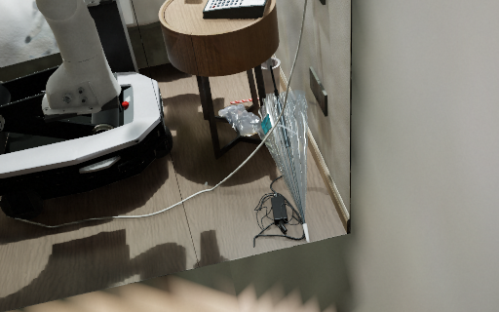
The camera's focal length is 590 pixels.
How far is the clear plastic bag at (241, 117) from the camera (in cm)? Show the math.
Physical span ≈ 8.5 cm
Opposite edges: (233, 127), (247, 111)
Span in pixels = √((247 - 233)² + (127 - 111)²) = 21 px
Depth = focal length · physical span / span in pixels = 590 · 8.5 / 21 = 238.8 cm
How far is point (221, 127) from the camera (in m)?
2.388
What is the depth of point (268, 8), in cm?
194.9
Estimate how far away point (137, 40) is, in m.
2.535
